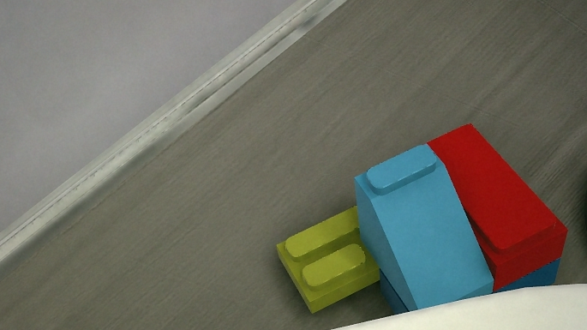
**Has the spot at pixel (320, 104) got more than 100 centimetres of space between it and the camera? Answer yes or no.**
No

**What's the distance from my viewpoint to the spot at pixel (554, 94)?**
About 38.7 centimetres

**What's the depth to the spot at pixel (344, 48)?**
About 41.6 centimetres

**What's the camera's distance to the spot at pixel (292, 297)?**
About 33.7 centimetres

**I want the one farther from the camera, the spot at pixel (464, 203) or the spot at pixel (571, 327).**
The spot at pixel (464, 203)

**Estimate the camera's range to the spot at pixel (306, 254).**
About 32.4 centimetres

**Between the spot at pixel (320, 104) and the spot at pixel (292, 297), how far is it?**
About 10.6 centimetres

